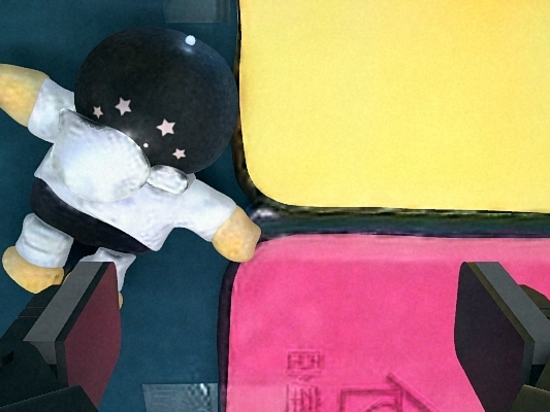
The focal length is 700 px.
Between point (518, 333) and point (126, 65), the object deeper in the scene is point (126, 65).
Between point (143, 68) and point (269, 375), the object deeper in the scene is point (269, 375).
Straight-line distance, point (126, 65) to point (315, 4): 123 mm.
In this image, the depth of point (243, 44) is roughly 416 mm.
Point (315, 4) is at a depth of 410 mm.
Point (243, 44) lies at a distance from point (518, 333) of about 330 mm.
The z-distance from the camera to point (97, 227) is 405 mm.
